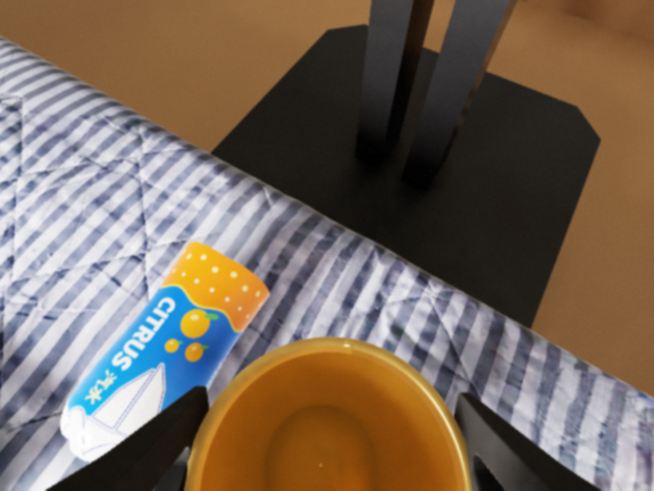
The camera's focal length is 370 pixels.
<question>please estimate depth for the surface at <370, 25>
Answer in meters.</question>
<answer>approximately 0.449 m</answer>
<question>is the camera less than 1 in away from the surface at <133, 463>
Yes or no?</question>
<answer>no</answer>
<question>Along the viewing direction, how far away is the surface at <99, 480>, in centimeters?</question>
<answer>approximately 6.1 cm</answer>
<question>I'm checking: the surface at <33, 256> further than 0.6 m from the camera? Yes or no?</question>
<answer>no</answer>
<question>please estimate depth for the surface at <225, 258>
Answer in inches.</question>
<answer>approximately 8.9 in</answer>
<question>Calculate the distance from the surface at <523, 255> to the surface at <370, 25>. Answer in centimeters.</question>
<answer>approximately 40.9 cm</answer>
